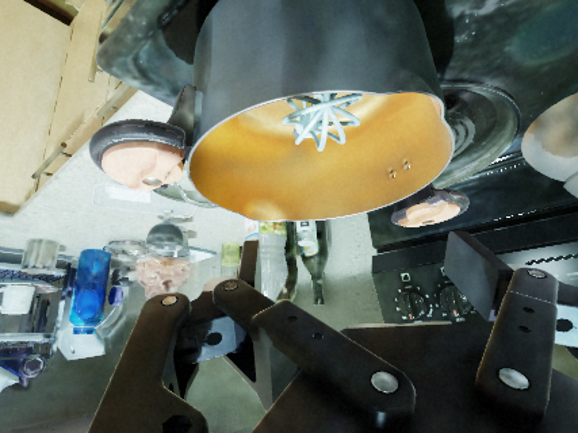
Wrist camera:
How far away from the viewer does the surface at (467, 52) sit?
35.5 centimetres

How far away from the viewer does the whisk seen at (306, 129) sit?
20.9 centimetres

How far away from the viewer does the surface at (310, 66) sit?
20.0 centimetres

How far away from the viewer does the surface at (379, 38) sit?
21.6 centimetres

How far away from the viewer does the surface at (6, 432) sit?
117.2 centimetres

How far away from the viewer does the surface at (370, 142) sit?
40.1 centimetres

